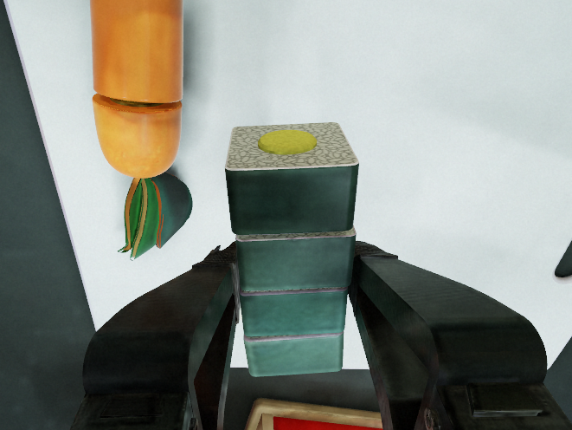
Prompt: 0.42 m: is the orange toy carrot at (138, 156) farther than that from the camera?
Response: no

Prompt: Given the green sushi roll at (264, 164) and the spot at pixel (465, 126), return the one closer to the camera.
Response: the green sushi roll at (264, 164)

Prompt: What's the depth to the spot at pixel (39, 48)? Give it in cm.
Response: 17.9 cm

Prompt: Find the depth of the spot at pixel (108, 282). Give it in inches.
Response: 9.8 in

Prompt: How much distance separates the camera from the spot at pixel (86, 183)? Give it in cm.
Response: 21.4 cm

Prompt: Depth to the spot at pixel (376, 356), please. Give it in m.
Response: 0.111 m

